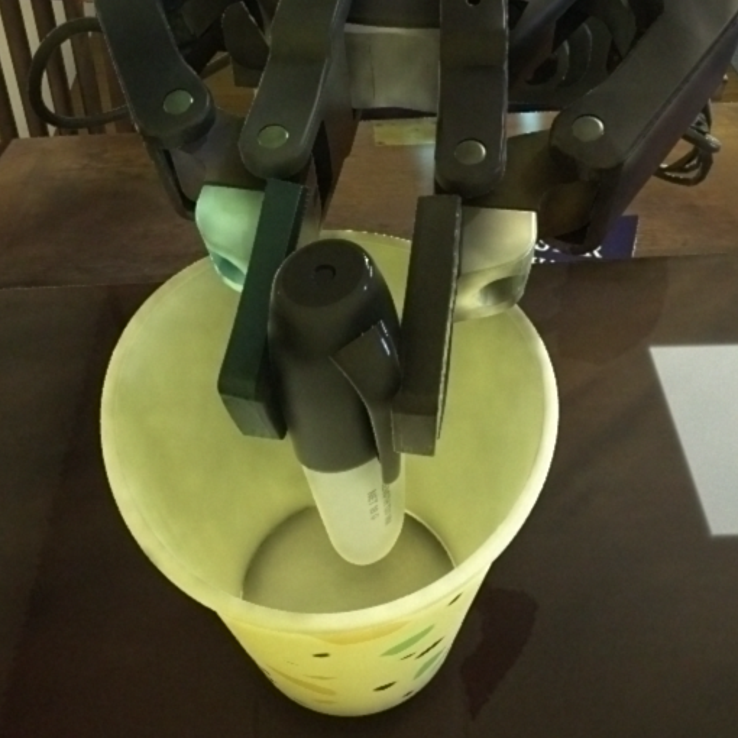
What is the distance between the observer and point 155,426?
0.17 meters

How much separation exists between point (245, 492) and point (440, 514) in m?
0.06

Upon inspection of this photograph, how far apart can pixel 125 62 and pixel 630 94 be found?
88mm

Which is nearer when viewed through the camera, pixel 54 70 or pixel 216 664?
pixel 216 664

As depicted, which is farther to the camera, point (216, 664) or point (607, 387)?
point (607, 387)

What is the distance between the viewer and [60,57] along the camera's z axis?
1103 millimetres

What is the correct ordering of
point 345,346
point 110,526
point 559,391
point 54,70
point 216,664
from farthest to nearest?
point 54,70, point 559,391, point 110,526, point 216,664, point 345,346

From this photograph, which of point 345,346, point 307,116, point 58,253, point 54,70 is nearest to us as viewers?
point 345,346

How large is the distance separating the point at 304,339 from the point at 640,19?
0.09m

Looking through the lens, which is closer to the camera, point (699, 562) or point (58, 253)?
point (699, 562)

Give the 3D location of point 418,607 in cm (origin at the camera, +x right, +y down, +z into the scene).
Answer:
(0.8, 3.6, 12.0)

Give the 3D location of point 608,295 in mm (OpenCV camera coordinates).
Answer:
(96, -29, 310)

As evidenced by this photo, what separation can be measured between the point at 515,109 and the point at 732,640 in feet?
2.96

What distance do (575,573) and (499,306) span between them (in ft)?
0.44

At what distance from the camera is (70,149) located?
877mm

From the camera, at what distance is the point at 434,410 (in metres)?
0.11

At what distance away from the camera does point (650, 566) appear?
240 millimetres

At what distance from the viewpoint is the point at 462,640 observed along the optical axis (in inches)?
8.94

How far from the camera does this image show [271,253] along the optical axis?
120 millimetres

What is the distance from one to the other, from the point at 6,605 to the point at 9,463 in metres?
0.05

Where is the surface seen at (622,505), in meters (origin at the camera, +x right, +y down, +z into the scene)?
(0.081, 0.043, 0.253)

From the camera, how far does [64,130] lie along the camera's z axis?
1.18 m

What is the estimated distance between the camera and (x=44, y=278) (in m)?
0.69
